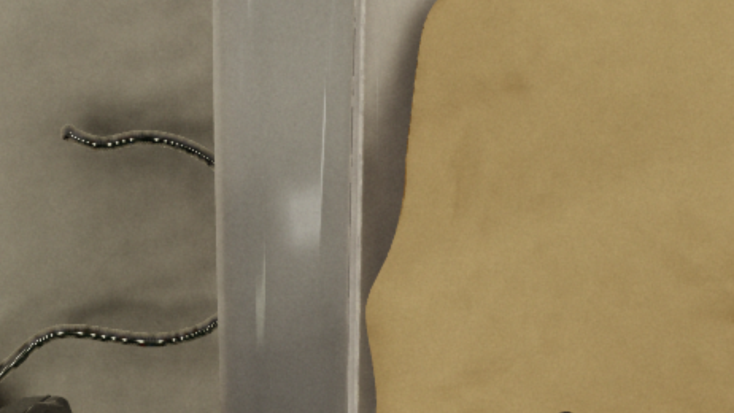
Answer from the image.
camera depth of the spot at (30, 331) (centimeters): 22.4
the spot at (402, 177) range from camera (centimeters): 23.3
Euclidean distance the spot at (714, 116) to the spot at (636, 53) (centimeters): 2.6
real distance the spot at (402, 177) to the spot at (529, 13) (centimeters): 4.7
